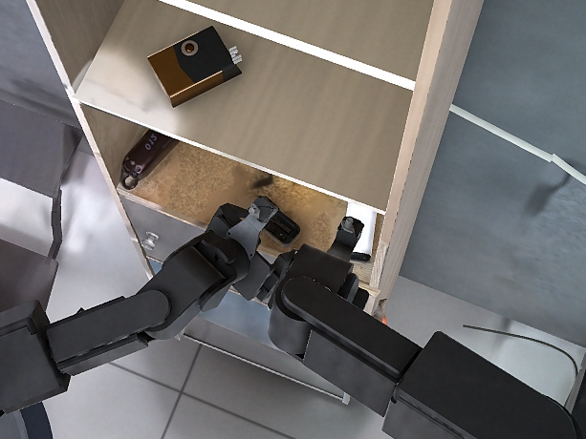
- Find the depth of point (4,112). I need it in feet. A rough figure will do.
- approximately 7 feet
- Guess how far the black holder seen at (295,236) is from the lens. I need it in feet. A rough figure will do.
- approximately 5 feet
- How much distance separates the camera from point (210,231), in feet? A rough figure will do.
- approximately 4 feet
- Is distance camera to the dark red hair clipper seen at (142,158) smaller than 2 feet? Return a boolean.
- false
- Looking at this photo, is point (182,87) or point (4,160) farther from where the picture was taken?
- point (4,160)
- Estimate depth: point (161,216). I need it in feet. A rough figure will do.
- approximately 5 feet
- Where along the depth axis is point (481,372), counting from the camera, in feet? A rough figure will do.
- approximately 3 feet
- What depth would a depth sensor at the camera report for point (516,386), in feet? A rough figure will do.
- approximately 3 feet
